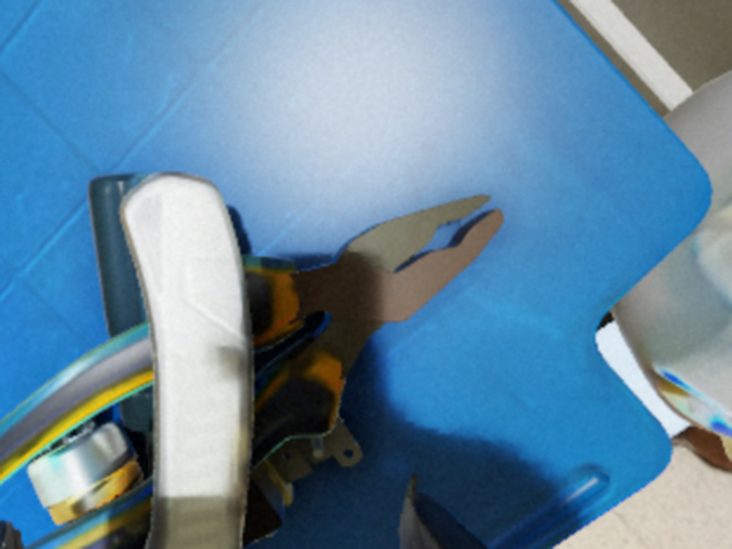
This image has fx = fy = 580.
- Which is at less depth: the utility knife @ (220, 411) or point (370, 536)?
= utility knife @ (220, 411)
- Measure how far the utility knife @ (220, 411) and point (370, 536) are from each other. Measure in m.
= 0.100
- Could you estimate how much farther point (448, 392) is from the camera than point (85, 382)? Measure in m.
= 0.054
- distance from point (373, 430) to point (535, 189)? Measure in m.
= 0.100
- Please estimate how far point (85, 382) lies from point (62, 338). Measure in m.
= 0.055
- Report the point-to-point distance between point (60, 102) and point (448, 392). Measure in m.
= 0.174
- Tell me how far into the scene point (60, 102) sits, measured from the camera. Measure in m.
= 0.194
